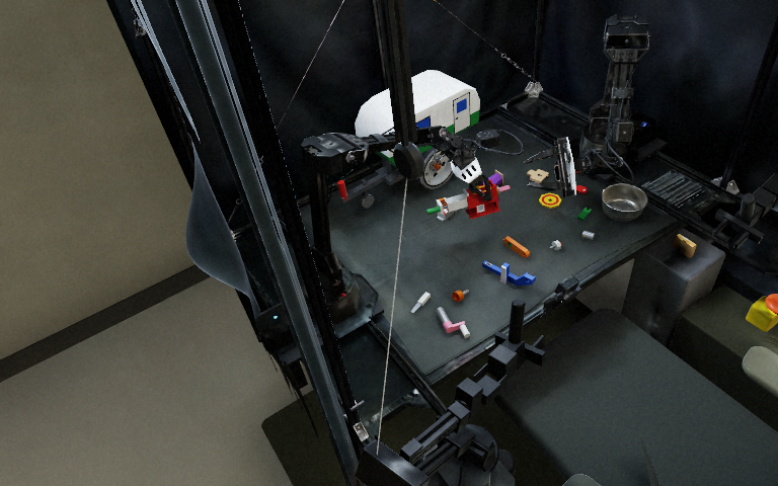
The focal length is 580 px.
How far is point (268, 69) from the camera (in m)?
1.484
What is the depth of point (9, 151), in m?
1.942
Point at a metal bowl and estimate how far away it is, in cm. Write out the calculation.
Position in the image: (626, 199)
Opposite edges: (603, 201), (648, 201)
Apparent size = 648 - 603 = 45 px
Actual size: about 11.6 cm
Depth = focal length * actual size / apparent size = 580 * 11.6 / 45 = 149.5 cm
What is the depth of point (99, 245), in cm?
230.5
